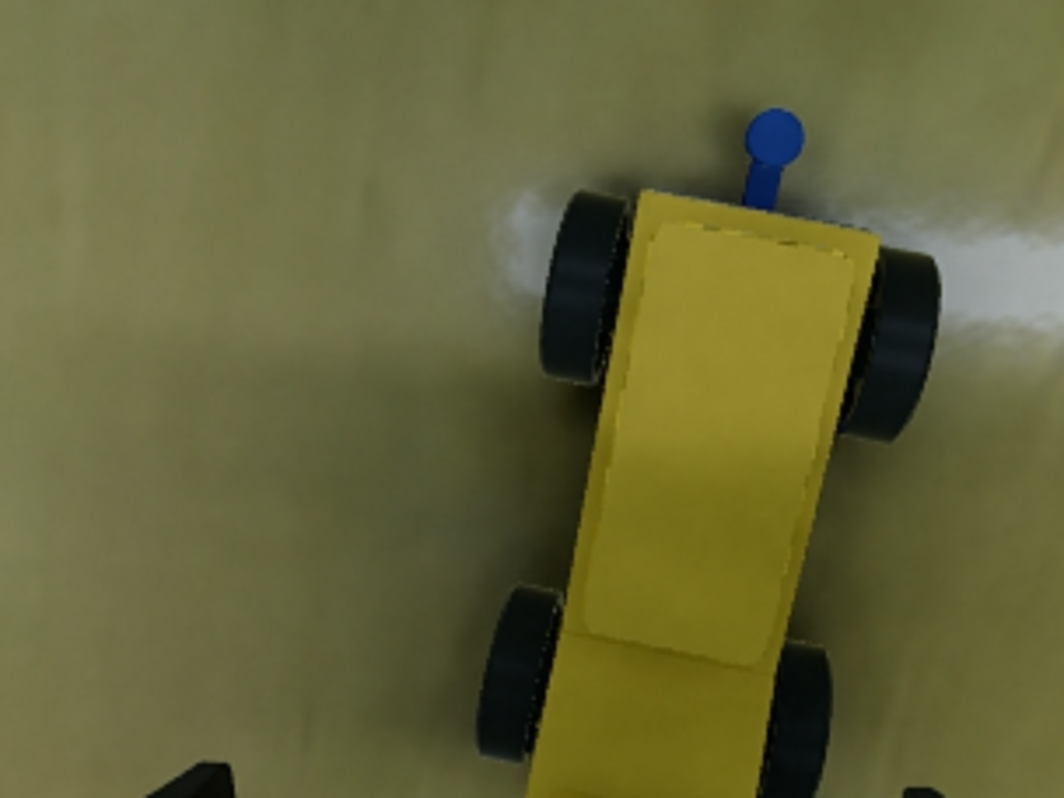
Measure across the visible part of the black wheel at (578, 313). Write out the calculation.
Physical size ≈ 2.6 cm
Endpoints: (565, 381), (603, 193)
Size in the image = √((603 − 565)² + (381 − 193)²) = 192 px
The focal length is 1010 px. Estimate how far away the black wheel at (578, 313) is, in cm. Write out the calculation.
Depth = focal length × physical size ÷ size in the image = 1010 × 2.6 ÷ 192 = 13.7 cm
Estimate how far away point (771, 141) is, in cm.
12.9
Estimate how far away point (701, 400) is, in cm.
13.0
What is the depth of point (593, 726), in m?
0.14
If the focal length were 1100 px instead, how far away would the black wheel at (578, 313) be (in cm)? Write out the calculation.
Depth = focal length × physical size ÷ size in the image = 1100 × 2.6 ÷ 192 = 14.9 cm
